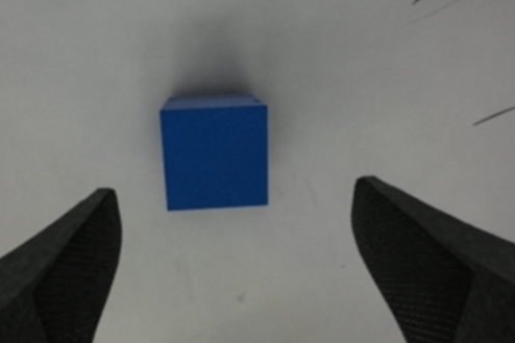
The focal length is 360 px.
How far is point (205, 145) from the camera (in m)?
0.164
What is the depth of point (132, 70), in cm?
20.3
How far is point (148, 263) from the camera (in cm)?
23.0
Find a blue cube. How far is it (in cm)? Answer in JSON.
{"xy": [204, 165], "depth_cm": 16.6}
